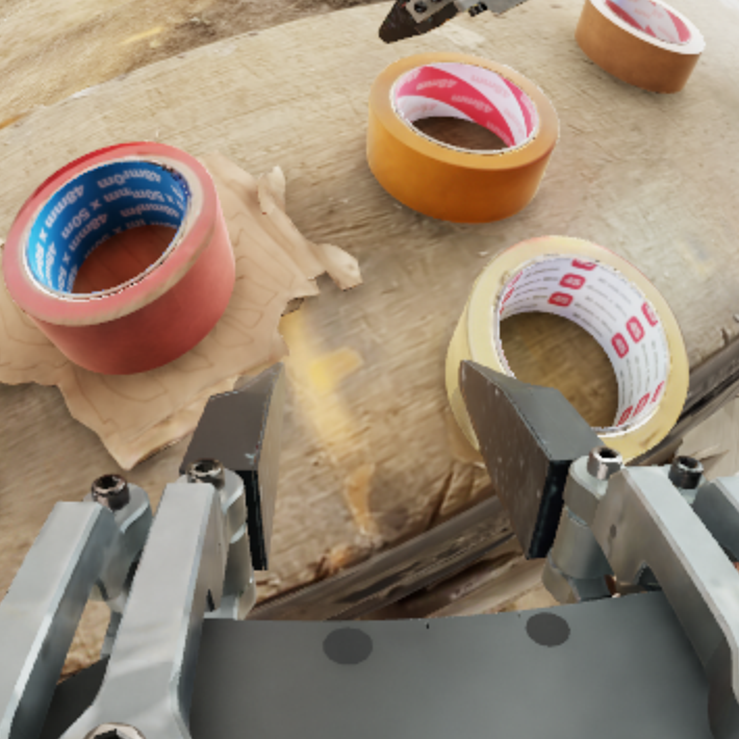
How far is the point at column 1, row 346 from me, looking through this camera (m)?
0.233 m from the camera.
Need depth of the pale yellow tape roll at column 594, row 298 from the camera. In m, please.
Its depth is about 0.241 m.
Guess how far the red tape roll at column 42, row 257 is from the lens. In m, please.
About 0.216 m from the camera.
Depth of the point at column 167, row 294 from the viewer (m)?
Its depth is about 0.197 m.
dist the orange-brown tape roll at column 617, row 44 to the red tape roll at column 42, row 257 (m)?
0.407 m or so.
